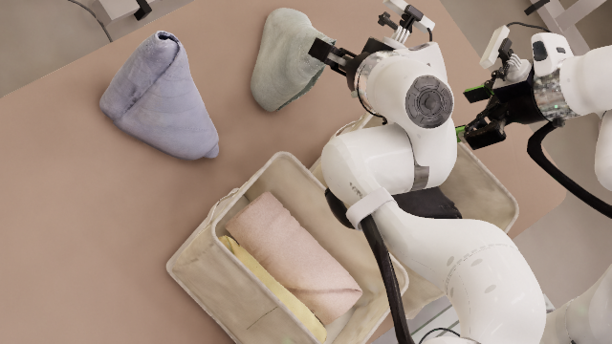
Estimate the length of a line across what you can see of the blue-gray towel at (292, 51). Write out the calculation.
True span: about 16.2 cm
Edges: (267, 110), (307, 17)
Span in the image = sqrt((307 - 267)^2 + (110 - 17)^2) = 101 px
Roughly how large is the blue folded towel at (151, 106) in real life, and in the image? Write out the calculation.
True span: about 14.0 cm
Edges: (112, 122), (197, 89)
Span in the image = sqrt((197 - 112)^2 + (122 - 89)^2) = 91 px
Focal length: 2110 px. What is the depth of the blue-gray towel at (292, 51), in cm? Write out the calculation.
Depth = focal length * true span / span in the image = 2110 * 16.2 / 101 = 338.4 cm
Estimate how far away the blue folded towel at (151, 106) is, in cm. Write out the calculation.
Depth = focal length * true span / span in the image = 2110 * 14.0 / 91 = 324.6 cm
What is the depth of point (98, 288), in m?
3.033
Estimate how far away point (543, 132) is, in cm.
313.7
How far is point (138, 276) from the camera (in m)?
3.078
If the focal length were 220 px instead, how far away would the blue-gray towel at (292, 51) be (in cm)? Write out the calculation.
Depth = focal length * true span / span in the image = 220 * 16.2 / 101 = 35.3 cm
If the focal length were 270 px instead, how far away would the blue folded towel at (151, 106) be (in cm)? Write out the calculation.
Depth = focal length * true span / span in the image = 270 * 14.0 / 91 = 41.5 cm
